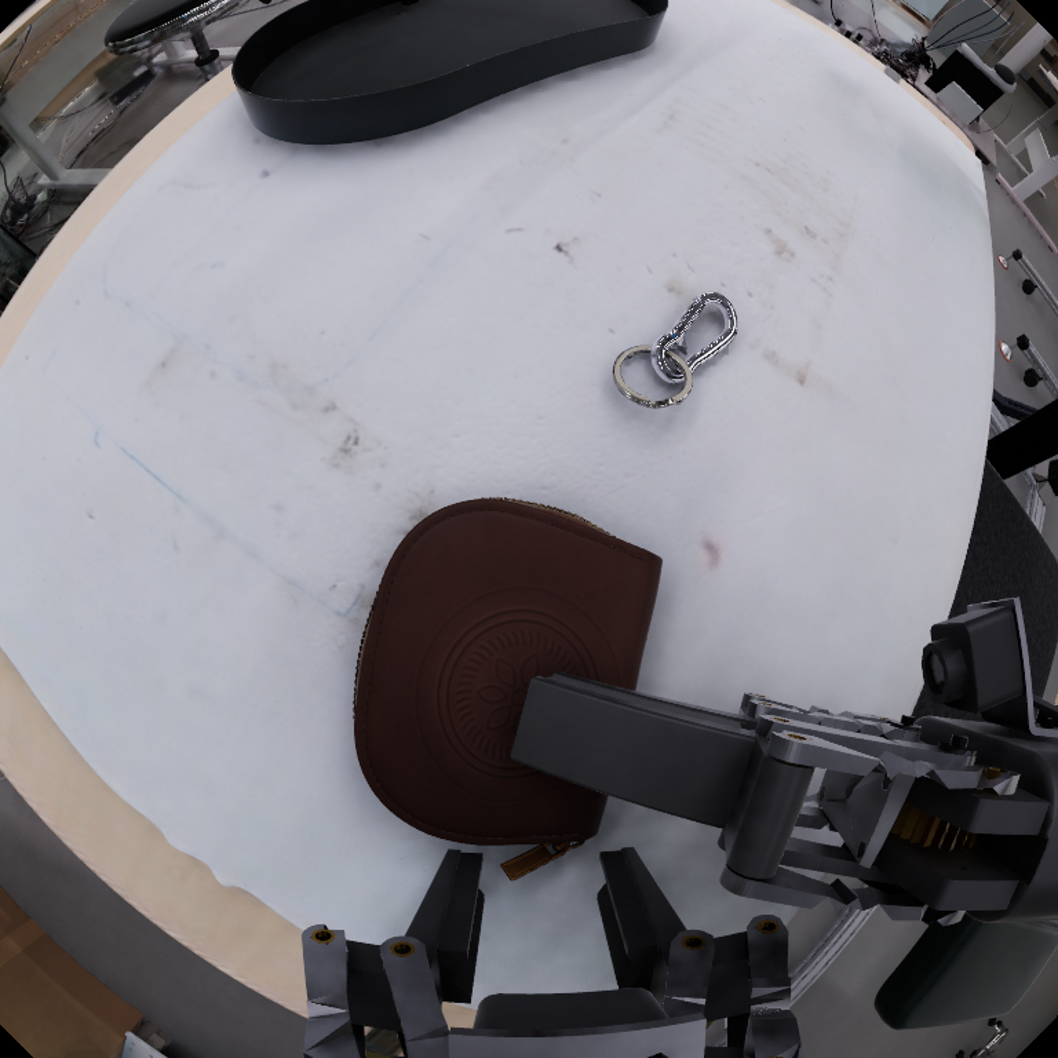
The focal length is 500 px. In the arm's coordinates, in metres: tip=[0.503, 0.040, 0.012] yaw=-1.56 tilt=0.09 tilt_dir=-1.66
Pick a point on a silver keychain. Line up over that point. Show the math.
Silver keychain: pixel (617, 383)
Spot straight below the gripper: (535, 854)
Error right in the image ≈ 0.029 m
Error up in the image ≈ 0.175 m
Image right, in the arm's axes = (cos(yaw), sin(yaw)) = (cos(-1.56), sin(-1.56)) = (0.011, -1.000)
Image up, in the arm's axes = (-sin(yaw), cos(yaw)) = (1.000, 0.011)
Move = error right * image right + error up * image up = 0.029 * (0.011, -1.000) + 0.175 * (1.000, 0.011) = (0.175, -0.027) m
Goal = tip + move = (0.503, 0.040) + (0.175, -0.027) = (0.678, 0.013) m
Distance to move = sqrt(0.175^2 + (-0.027)^2) = 0.177 m
Lined up to begin with (within 0.02 m)? 0.177 >= 0.02, so no
